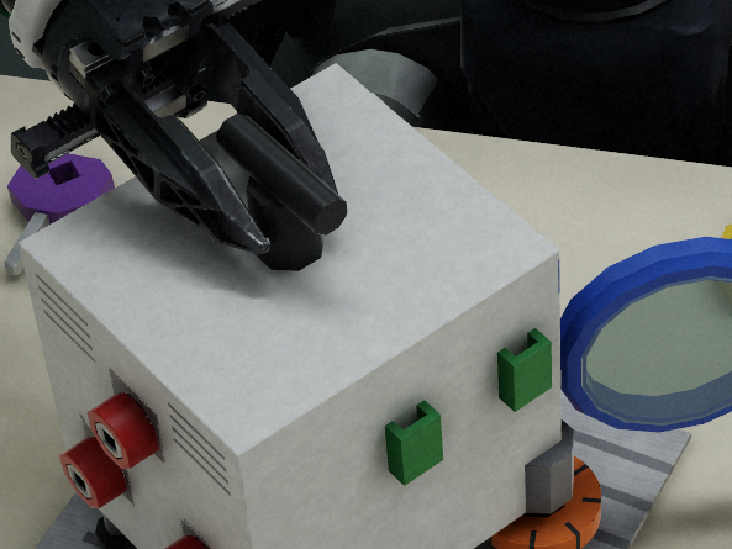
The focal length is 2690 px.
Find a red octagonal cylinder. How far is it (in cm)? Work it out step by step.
Position in the image: (136, 433)
Endpoints: (105, 401), (142, 460)
Span in the image = sqrt((142 - 105)^2 + (460 - 401)^2) = 70 px
True span ≈ 2.3 cm
Distance = focal length * true span / span in the image = 2690 * 2.3 / 70 = 88.4 cm
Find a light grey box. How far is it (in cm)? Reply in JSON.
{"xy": [386, 357], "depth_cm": 85.8}
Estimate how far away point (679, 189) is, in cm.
114.2
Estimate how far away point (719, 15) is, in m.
1.295
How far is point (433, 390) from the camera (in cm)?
88.7
